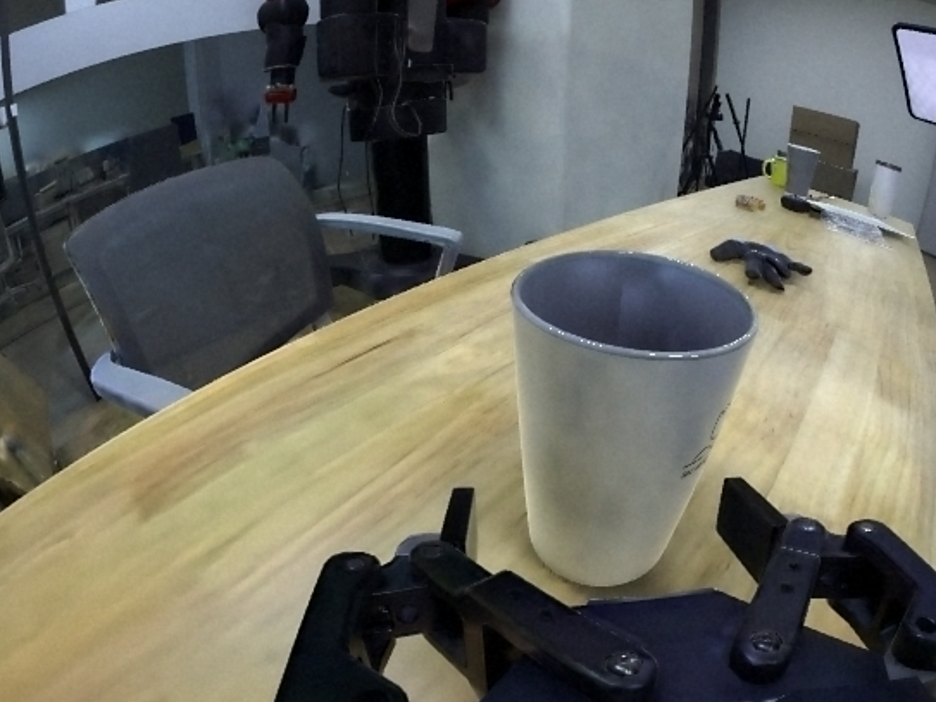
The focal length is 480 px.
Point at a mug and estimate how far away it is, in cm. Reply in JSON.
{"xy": [604, 409], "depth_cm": 13.6}
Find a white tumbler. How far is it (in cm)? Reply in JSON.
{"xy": [881, 194], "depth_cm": 99.3}
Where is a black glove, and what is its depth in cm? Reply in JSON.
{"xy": [754, 252], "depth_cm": 53.9}
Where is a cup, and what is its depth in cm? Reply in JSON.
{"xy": [802, 164], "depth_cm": 96.5}
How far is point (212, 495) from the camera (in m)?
0.236
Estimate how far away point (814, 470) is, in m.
0.263
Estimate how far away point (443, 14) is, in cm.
119.9
